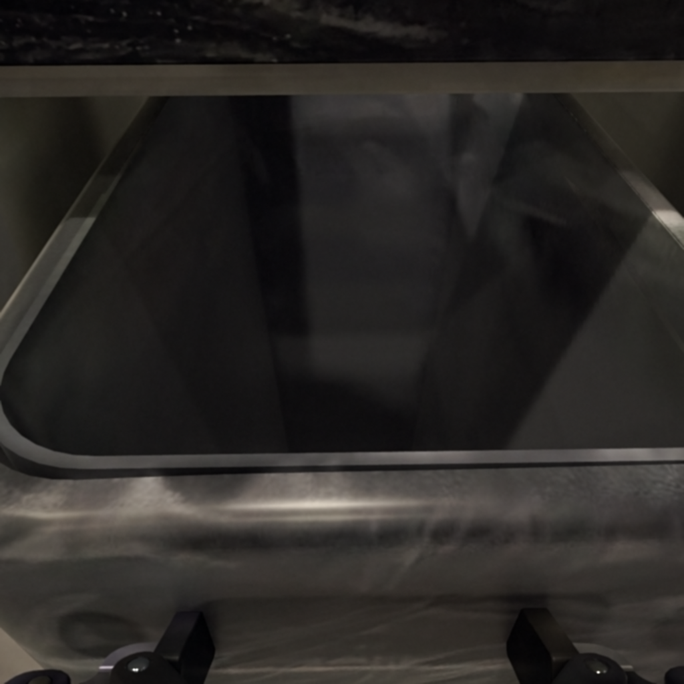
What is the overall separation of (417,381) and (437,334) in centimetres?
11.8

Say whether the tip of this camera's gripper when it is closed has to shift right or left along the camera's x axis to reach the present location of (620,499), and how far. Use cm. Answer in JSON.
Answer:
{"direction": "right", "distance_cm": 6.3}

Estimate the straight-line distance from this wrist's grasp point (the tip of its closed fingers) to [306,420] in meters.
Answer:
0.68

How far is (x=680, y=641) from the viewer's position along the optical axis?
6.66 inches

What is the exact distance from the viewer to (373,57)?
190 mm

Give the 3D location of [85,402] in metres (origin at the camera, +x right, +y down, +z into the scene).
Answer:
(-0.101, 0.024, 0.228)

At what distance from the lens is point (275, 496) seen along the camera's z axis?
0.14 m

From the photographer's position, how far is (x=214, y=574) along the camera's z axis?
0.472ft

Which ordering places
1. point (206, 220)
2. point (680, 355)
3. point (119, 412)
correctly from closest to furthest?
1. point (680, 355)
2. point (119, 412)
3. point (206, 220)

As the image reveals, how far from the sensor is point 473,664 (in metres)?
0.18

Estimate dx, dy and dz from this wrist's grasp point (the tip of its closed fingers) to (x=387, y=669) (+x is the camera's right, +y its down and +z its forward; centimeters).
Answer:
(0.9, 2.2, 0.0)

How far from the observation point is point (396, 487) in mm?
145

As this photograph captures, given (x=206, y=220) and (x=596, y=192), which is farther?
(x=206, y=220)

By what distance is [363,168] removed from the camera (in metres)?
0.62

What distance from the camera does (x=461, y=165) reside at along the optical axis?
589mm

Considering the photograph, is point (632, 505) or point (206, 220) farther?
point (206, 220)

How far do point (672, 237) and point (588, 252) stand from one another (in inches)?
2.87

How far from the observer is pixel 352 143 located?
1.973 feet

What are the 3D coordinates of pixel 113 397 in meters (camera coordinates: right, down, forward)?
(-0.101, 0.025, 0.255)

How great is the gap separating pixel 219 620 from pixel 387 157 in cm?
53.5

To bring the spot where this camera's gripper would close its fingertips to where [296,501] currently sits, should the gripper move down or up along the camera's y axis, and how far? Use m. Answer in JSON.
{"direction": "up", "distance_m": 0.042}

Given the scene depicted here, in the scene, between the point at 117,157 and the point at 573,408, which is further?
the point at 573,408

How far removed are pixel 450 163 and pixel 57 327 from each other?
48.6cm

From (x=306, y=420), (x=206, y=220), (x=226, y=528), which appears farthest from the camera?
(x=306, y=420)

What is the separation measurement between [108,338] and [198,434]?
0.495ft

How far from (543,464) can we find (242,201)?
0.50m

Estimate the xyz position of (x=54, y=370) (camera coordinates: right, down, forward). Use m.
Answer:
(-0.102, 0.010, 0.205)
